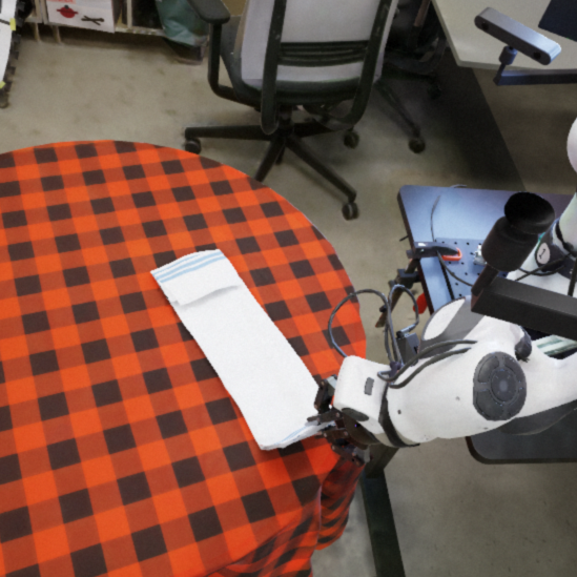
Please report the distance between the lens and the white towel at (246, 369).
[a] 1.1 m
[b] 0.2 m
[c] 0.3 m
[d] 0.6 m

[a]

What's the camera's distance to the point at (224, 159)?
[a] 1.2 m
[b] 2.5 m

[b]

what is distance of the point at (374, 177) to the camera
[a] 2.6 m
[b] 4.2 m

[a]

